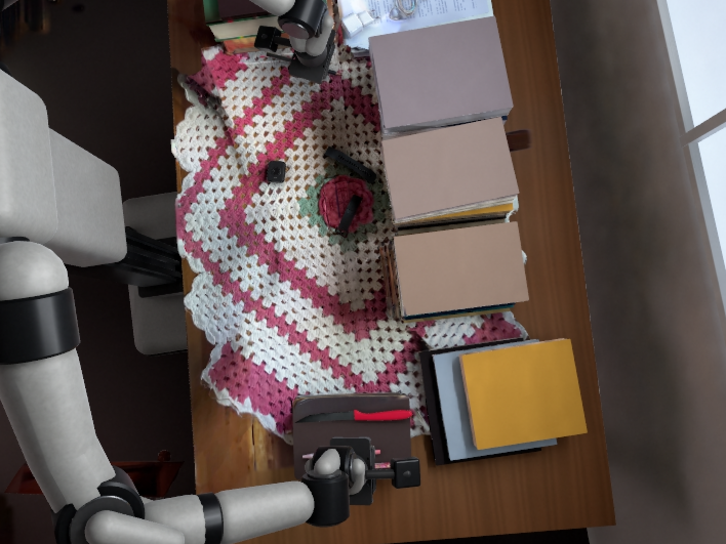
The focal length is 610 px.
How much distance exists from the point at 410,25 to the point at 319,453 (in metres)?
0.835

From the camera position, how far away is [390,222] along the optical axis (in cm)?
121.1

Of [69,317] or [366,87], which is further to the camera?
[366,87]

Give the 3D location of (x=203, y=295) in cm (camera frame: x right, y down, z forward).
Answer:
(-31.7, 4.7, 120.3)

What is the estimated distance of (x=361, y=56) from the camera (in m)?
1.235

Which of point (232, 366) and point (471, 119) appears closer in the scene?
point (471, 119)

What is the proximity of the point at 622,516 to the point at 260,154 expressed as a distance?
1.270 meters

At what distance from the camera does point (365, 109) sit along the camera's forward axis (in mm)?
1232

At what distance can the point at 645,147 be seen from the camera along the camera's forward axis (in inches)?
44.81

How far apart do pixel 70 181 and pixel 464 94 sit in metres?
0.656

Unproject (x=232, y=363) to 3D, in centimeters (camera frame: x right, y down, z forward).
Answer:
(-25.7, 17.9, 119.2)

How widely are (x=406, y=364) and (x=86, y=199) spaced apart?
2.098 feet

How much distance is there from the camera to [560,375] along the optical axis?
1.105 metres

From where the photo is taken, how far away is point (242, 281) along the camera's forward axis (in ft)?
3.953

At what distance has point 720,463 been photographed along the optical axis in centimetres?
105.7

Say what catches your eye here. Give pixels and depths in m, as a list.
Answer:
- crocheted tablecloth (261, 374): 1.187 m
- yellow book (502, 386): 1.103 m
- pale blue book (456, 423): 1.133 m
- paperback (470, 157): 1.043 m

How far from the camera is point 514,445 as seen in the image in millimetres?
1130
